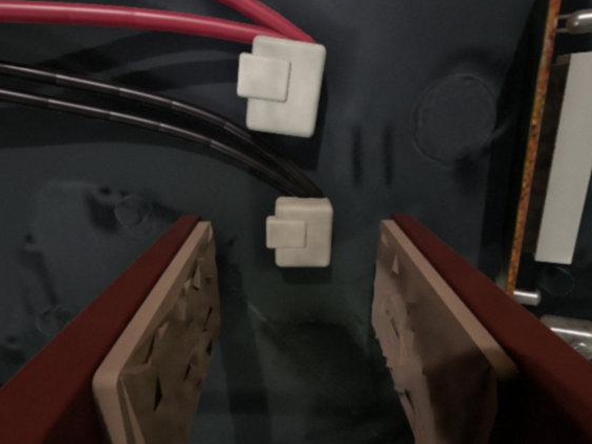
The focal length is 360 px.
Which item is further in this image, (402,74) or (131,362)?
(402,74)

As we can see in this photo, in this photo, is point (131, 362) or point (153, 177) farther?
point (153, 177)

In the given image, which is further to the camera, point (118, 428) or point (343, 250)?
point (343, 250)

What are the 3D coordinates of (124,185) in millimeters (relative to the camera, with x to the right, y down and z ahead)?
(-36, -8, 76)

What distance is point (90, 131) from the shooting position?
7.2 cm

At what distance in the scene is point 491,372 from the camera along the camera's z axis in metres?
0.030

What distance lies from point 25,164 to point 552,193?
0.340ft

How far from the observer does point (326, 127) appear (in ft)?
0.239

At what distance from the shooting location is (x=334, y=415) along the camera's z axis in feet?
0.328

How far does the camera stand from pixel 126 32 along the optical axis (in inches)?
2.60

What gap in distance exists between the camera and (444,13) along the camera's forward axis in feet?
0.218

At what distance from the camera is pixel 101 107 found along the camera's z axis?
66 millimetres

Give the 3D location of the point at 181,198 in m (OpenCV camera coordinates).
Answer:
(-0.025, -0.005, 0.077)

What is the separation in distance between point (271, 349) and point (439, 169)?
2.33 inches

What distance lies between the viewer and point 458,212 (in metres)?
0.080

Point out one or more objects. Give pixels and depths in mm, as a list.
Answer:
- white connector (292, 243): 71 mm

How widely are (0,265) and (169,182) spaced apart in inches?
1.76

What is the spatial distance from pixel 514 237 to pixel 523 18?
41mm
